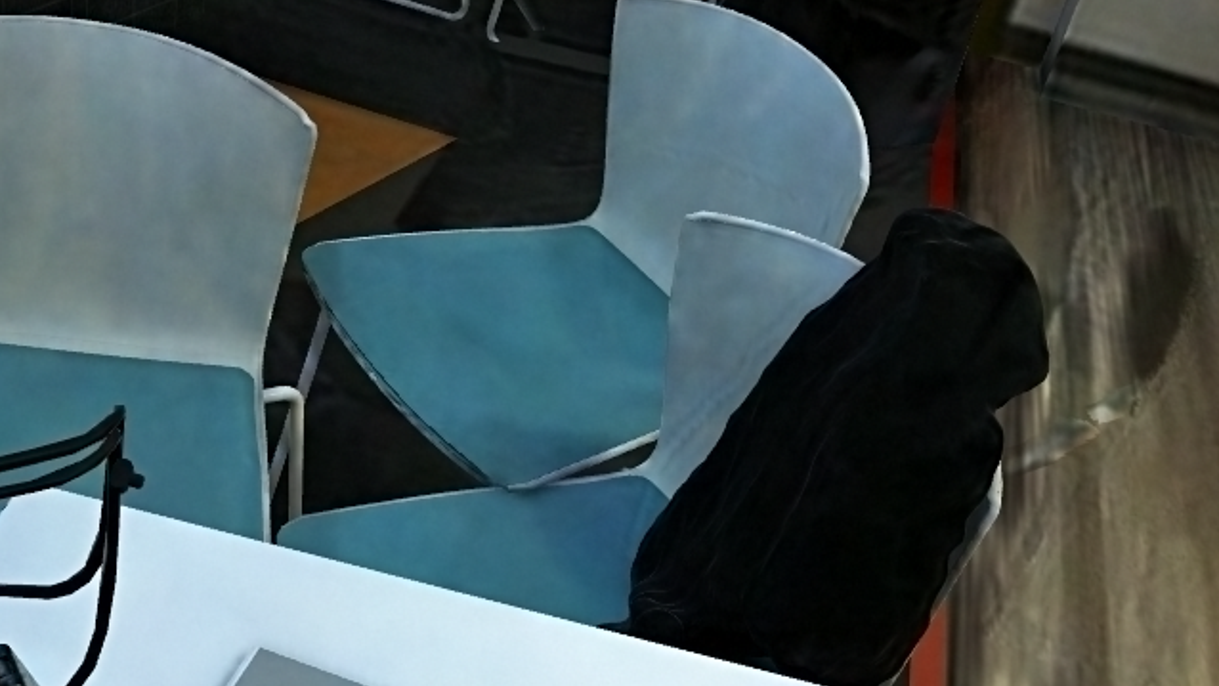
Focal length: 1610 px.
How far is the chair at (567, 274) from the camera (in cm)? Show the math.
Physical size ~ 62.4 cm
Endpoints: (399, 409), (827, 66)
Size in pixels = sqrt((827 - 399)**2 + (409 - 66)**2) = 548 px
Distance from the camera = focal length * physical size / size in pixels = 1610 * 62.4 / 548 = 183.3 cm
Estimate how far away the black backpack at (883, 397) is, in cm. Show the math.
Physical size ~ 42.0 cm
Endpoints: (747, 655), (976, 223)
Size in pixels = sqrt((976 - 747)**2 + (655 - 223)**2) = 489 px
Distance from the camera = focal length * physical size / size in pixels = 1610 * 42.0 / 489 = 138.3 cm
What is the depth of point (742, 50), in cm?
189.5
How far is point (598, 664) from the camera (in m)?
1.13
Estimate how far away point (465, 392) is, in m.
1.76
